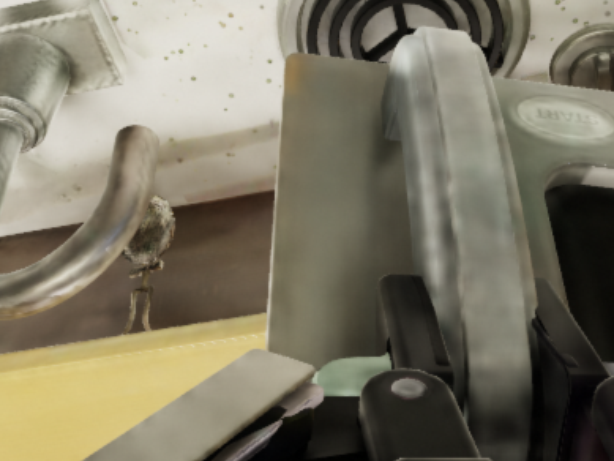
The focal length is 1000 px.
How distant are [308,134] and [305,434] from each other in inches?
4.50

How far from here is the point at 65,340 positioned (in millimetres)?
575

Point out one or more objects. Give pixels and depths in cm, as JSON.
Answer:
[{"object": "hanging utensil", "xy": [139, 251], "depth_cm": 53.8}]

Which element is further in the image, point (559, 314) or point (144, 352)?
point (144, 352)

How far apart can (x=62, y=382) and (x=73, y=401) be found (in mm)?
12

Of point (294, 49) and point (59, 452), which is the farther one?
point (294, 49)

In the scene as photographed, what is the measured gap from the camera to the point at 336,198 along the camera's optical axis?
0.688ft

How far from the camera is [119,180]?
409mm

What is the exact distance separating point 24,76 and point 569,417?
0.414 meters

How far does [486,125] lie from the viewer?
18.0cm

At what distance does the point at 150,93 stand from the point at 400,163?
370 millimetres

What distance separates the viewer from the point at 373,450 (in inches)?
4.55

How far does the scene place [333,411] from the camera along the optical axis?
0.131 meters

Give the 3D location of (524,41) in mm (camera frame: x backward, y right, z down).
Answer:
(-525, 116, -101)

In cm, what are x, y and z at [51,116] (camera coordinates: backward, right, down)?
(-50.7, -13.0, -5.8)

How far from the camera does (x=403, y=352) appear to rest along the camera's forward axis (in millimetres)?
141

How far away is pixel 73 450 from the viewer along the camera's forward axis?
0.382 m

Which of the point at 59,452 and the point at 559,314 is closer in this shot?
the point at 559,314
